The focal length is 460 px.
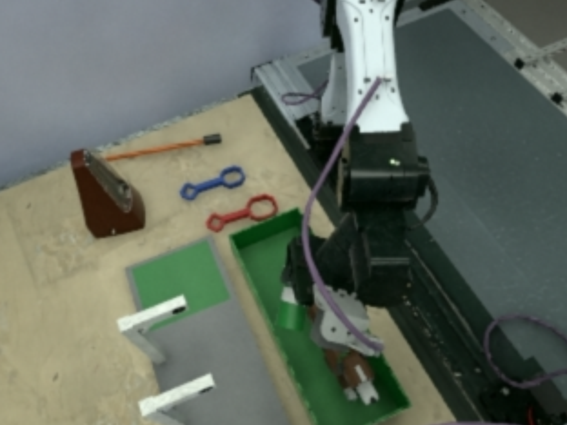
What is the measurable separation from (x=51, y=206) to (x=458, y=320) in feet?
2.644

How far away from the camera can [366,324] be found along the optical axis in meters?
0.538

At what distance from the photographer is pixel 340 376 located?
73.7cm

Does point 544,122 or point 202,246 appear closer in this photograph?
point 202,246

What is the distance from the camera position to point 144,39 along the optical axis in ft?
2.963

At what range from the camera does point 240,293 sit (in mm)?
829

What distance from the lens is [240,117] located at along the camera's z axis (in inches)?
40.79

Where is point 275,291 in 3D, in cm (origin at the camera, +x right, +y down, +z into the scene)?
(-1.9, 14.2, 82.7)

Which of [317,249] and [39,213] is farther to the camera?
[39,213]

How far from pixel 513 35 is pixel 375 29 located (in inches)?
31.31

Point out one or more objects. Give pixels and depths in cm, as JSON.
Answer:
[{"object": "base board", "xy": [213, 409], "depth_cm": 72.1}, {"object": "brown wooden metronome", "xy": [106, 226], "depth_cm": 85.4}, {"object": "red ring connector", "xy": [266, 197], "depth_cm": 91.7}]

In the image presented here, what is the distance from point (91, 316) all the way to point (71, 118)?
441 mm

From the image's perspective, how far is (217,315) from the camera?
0.798m

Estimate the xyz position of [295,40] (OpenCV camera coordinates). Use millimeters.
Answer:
(21, -403, 1104)

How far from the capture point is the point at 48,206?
0.921m

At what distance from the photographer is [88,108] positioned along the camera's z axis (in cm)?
96.6

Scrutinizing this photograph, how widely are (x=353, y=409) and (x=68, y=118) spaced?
2.633 ft

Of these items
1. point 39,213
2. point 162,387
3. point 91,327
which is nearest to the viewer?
point 162,387
